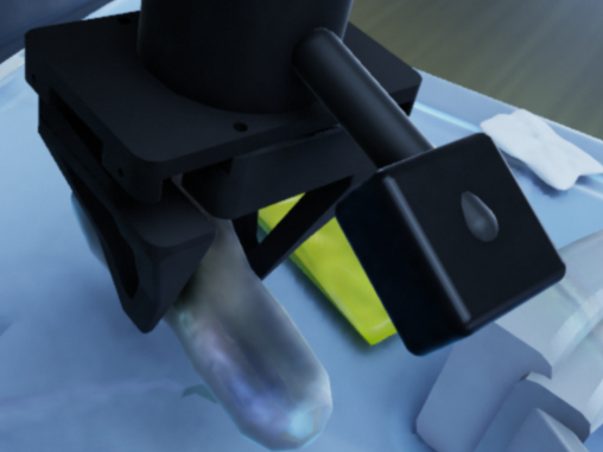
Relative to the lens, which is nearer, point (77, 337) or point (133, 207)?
point (133, 207)

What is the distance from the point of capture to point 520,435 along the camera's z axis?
0.31 m

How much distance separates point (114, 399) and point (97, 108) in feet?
0.54

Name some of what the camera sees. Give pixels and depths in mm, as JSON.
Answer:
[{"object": "light blue storage box", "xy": [12, 67], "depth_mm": 489}]

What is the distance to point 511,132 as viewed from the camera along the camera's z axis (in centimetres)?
52.5

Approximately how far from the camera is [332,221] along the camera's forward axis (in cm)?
41.3

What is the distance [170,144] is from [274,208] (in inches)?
8.36

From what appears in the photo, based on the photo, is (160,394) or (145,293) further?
(160,394)

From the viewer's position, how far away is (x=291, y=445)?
0.26m

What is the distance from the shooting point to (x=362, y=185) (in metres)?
0.19

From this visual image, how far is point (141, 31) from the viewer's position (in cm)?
22.5

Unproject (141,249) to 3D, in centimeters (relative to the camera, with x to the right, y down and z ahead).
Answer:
(-4.3, 0.6, 22.3)

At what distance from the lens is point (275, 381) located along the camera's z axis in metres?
0.26

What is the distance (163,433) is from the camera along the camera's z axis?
1.086 ft

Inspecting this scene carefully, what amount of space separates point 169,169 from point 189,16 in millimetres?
39

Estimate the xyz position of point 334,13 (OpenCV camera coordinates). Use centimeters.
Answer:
(0.8, -5.5, 21.3)

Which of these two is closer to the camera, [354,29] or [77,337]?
[354,29]

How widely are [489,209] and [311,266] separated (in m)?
0.21
